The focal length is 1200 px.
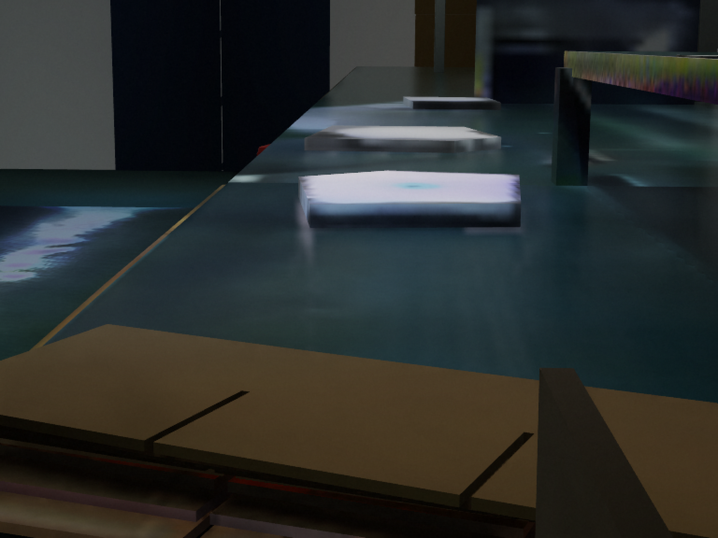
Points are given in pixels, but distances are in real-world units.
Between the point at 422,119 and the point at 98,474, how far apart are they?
1681 millimetres

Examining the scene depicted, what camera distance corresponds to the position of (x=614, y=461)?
8.2 centimetres

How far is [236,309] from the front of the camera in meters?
0.572

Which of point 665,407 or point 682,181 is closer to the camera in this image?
point 665,407

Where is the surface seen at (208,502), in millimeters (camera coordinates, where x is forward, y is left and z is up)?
(315, 39, -61)

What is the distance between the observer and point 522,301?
0.595 metres

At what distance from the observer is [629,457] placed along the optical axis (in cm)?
29.5

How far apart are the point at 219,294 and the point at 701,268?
10.97 inches

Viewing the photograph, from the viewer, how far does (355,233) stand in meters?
0.802

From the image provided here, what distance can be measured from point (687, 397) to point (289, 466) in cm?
20.2

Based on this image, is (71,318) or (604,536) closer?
(604,536)

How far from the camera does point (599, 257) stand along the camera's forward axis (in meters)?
0.718

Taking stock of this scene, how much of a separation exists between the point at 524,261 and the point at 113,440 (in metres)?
0.427

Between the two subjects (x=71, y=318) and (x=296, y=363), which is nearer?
(x=296, y=363)

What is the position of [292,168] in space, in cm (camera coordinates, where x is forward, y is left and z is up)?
(120.1, 6.7, 10.1)

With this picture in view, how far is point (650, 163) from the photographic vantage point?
1274mm

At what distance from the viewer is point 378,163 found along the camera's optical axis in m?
1.253
